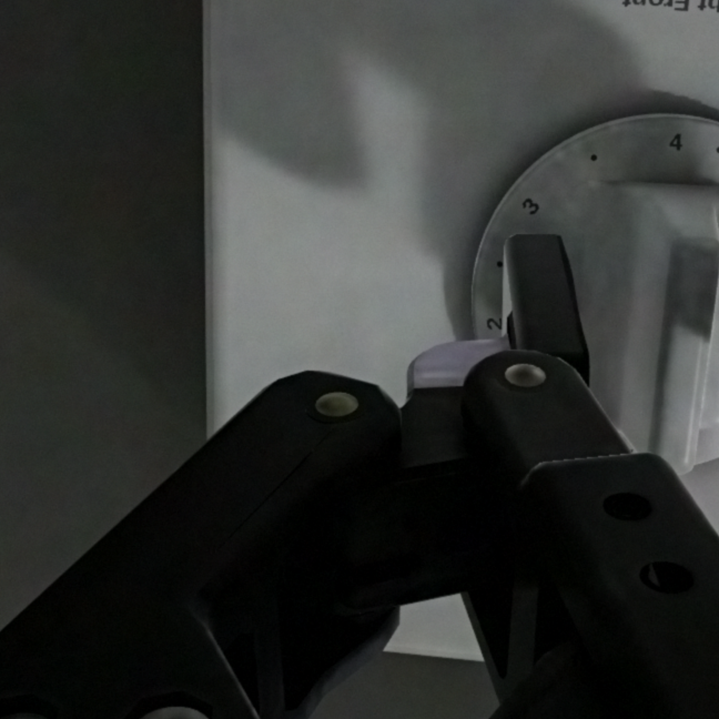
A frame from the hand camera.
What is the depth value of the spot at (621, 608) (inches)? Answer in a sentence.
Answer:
Measured from the camera, the spot at (621, 608) is 3.5 in away.
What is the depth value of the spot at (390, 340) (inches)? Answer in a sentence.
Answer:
Measured from the camera, the spot at (390, 340) is 8.0 in away.
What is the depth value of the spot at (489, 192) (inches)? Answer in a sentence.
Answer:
Measured from the camera, the spot at (489, 192) is 7.7 in away.
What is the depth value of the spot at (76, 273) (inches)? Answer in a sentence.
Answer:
Measured from the camera, the spot at (76, 273) is 12.7 in away.
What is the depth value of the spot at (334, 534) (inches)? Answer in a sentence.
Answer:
Measured from the camera, the spot at (334, 534) is 4.8 in away.
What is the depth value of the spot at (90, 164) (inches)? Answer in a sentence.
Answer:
Measured from the camera, the spot at (90, 164) is 12.7 in away.
